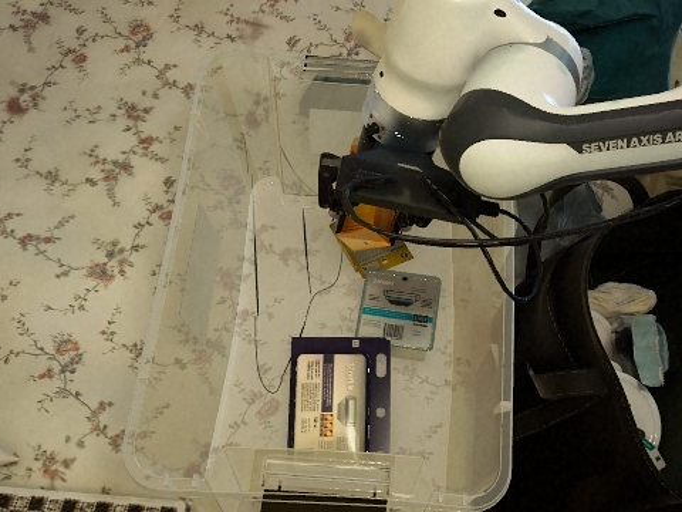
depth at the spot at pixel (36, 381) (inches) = 47.8
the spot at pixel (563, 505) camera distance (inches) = 39.2
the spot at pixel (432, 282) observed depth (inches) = 49.3
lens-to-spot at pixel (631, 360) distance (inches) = 45.8
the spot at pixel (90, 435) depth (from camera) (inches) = 46.3
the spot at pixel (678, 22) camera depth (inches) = 49.8
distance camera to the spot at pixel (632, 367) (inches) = 45.9
